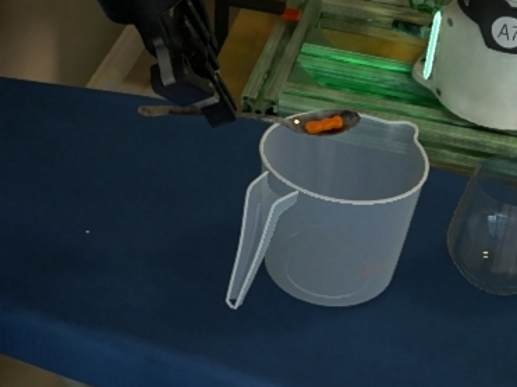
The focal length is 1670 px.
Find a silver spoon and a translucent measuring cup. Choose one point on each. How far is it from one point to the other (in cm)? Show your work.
Silver spoon: at (300, 125), depth ≈ 132.2 cm
Translucent measuring cup: at (344, 228), depth ≈ 129.1 cm
Offset across the image ≈ 8.7 cm
Depth offset = 132.2 - 129.1 = 3.1 cm
Distance = √(offset across the image² + depth offset²) = √(8.7² + 3.1²) = 9.2 cm
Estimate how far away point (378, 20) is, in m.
1.84
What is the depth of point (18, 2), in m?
2.53
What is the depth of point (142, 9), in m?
1.20
